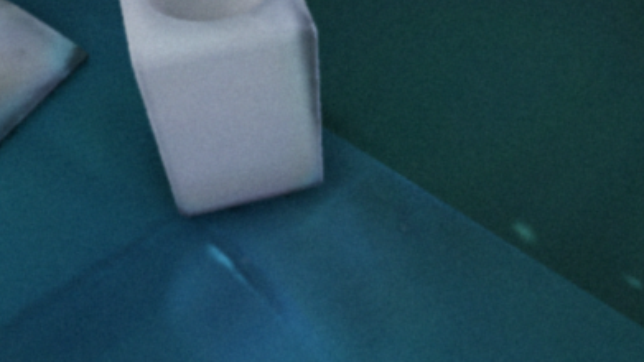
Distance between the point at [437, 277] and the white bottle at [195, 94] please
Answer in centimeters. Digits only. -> 10.3
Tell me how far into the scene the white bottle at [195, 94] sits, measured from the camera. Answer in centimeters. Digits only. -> 21.7
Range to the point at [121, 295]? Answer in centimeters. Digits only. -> 24.5
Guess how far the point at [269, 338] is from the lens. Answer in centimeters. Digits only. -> 23.4
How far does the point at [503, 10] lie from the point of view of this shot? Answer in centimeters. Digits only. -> 33.9
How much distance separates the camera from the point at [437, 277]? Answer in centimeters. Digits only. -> 24.6
